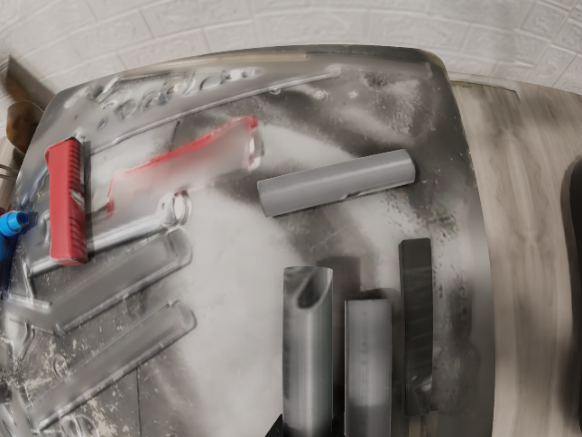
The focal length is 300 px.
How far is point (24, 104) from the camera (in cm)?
43.4
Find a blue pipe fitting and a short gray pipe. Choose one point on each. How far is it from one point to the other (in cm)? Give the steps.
Blue pipe fitting: pixel (6, 230), depth ≈ 15.4 cm
Short gray pipe: pixel (334, 188), depth ≈ 16.5 cm
Gap in the image plane ≈ 29.6 cm
Depth gap = 16.5 - 15.4 = 1.1 cm
Straight-line distance = sqrt(gap in the image plane^2 + depth gap^2) = sqrt(29.6^2 + 1.1^2) = 29.6 cm
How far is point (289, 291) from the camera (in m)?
0.124
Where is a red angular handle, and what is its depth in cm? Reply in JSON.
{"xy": [68, 238], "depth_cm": 15.3}
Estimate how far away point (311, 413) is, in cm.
10.3
